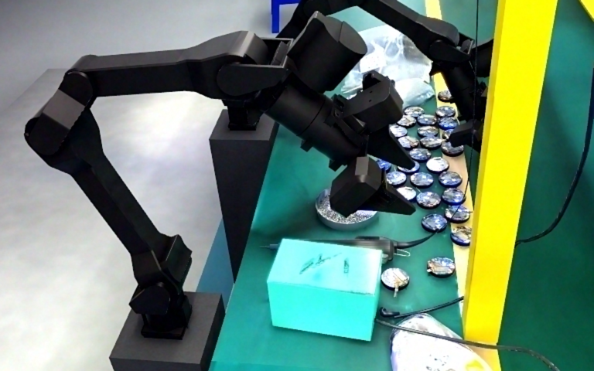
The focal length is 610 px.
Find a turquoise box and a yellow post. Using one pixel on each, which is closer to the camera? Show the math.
Turquoise box: pixel (311, 276), depth ≈ 87.0 cm
Yellow post: pixel (508, 80), depth ≈ 63.5 cm
Compare the depths: 63.5 < 87.0
Closer to the camera: yellow post
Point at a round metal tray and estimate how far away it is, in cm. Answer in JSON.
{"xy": [321, 201], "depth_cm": 115.7}
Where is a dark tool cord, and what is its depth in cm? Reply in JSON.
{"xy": [401, 246], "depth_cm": 101.8}
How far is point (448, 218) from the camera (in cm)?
109.2
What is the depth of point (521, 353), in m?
0.867
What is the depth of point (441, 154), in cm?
127.6
